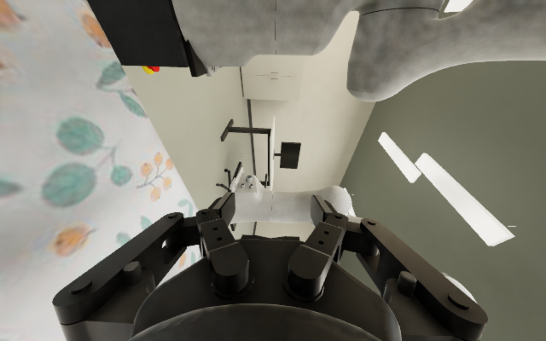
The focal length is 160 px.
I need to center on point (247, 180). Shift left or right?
left
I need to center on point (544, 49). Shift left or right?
right
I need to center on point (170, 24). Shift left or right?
left
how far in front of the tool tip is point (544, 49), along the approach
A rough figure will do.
~0.07 m
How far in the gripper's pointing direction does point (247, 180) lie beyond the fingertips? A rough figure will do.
~0.42 m
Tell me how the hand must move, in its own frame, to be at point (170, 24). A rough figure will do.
0.15 m to the left / 0.22 m up / 0.13 m forward
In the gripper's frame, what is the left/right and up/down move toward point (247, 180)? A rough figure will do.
0.10 m to the left / 0.10 m down
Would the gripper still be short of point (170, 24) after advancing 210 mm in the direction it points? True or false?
false
